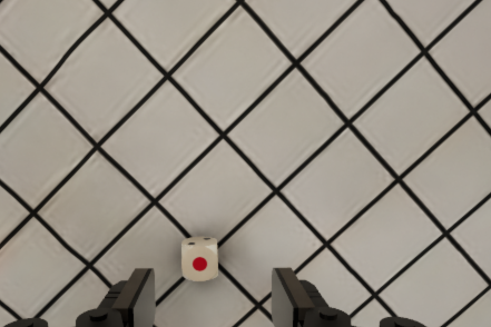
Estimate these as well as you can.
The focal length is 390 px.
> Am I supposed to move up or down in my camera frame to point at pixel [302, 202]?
Go up to aim at pixel [302, 202].
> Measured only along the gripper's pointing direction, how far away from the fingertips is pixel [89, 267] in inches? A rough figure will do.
About 2 inches along the axis.
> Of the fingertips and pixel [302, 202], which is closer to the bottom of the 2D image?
The fingertips are nearer the bottom of the 2D image than pixel [302, 202].
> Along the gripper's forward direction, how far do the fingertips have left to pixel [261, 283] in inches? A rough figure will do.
2 inches.
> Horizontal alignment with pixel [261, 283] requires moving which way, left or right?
Right, I think.
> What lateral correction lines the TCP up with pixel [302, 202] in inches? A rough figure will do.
Roughly 2 inches right.
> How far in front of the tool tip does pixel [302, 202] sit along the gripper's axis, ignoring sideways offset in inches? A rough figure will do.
Still 2 inches.
